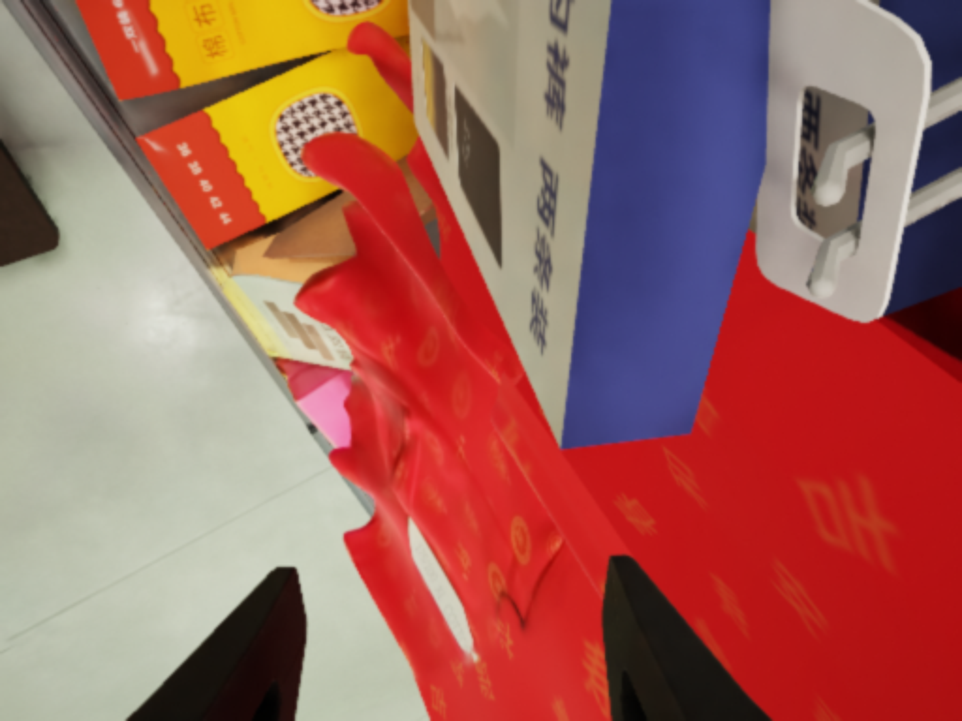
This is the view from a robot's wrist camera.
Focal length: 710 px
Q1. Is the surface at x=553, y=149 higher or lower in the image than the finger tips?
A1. higher

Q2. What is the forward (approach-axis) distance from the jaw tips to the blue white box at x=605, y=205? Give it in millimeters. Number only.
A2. 38

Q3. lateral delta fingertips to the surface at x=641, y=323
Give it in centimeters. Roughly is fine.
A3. right: 3

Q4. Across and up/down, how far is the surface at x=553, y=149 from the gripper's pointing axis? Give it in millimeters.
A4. right: 17, then up: 50

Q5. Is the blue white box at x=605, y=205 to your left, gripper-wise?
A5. nope

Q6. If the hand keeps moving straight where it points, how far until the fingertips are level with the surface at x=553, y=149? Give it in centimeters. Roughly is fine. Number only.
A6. 5

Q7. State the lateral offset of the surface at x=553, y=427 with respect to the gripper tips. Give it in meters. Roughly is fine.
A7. right: 0.02

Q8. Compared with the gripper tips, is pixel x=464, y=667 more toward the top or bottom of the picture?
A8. bottom

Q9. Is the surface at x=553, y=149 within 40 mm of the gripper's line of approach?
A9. nope

